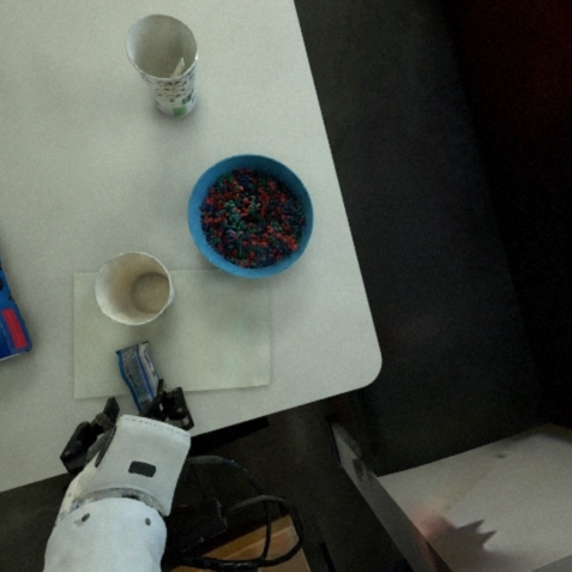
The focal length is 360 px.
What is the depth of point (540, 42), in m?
0.729
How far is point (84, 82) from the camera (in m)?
0.552
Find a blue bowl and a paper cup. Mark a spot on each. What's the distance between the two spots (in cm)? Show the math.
Blue bowl: pixel (288, 176), depth: about 52.8 cm
Paper cup: pixel (132, 293), depth: about 53.2 cm
Gap in the image plane: about 28.4 cm
Depth gap = 53.2 - 52.8 = 0.4 cm
Total distance = sqrt(gap in the image plane^2 + depth gap^2) = sqrt(28.4^2 + 0.4^2) = 28.4 cm
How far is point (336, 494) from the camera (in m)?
1.307
